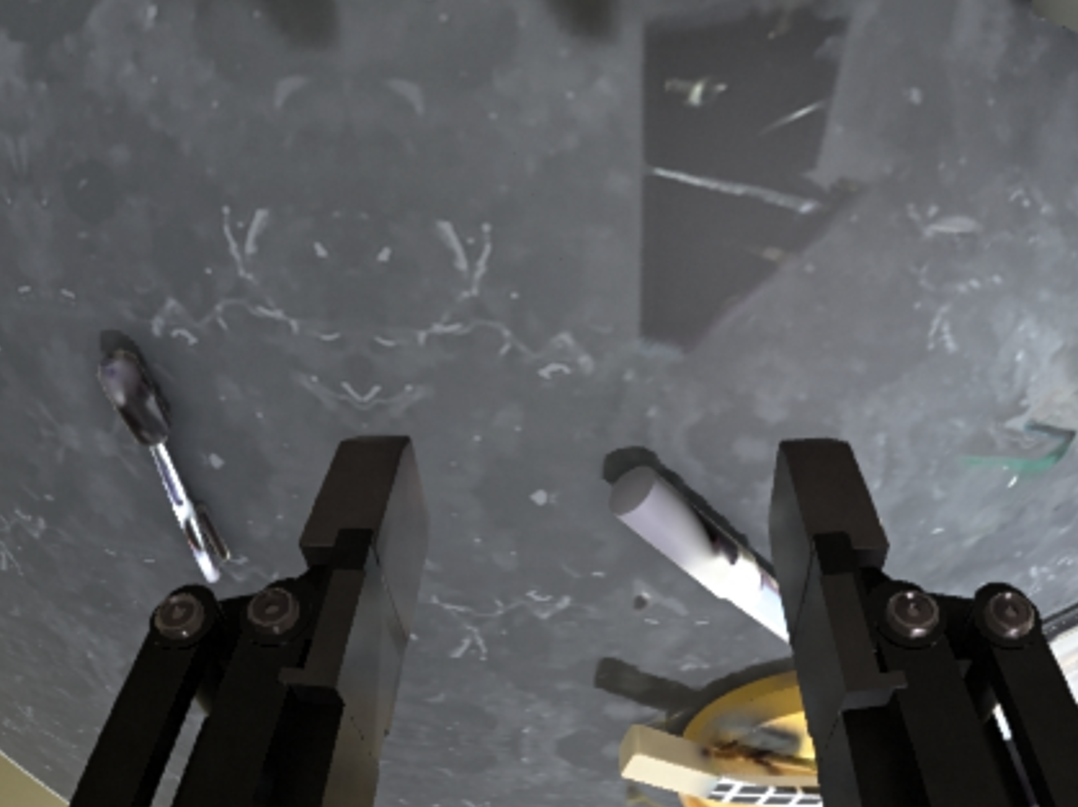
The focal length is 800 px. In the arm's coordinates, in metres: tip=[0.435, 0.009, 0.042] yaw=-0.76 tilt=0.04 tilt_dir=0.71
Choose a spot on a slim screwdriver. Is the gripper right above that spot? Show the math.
Slim screwdriver: at (140, 403)
Going straight down, the gripper lands at: (597, 213)
Offset right in the picture ≈ -0.120 m
Offset up in the picture ≈ -0.046 m
Picture right, in the arm's axes = (cos(yaw), sin(yaw)) = (cos(-0.76), sin(-0.76)) = (0.725, -0.689)
Picture up, in the arm's axes = (-sin(yaw), cos(yaw)) = (0.689, 0.725)
Move = offset right × picture right + offset up × picture up = -0.120 × (0.725, -0.689) + (-0.046) × (0.689, 0.725) = (-0.119, 0.049) m
Target = tip + move = (0.435, 0.009) + (-0.119, 0.049) = (0.316, 0.058) m
Distance to move = √((-0.119)² + 0.049²) = 0.129 m
Lined up (within 0.02 m)? 0.129 ≥ 0.02, so no
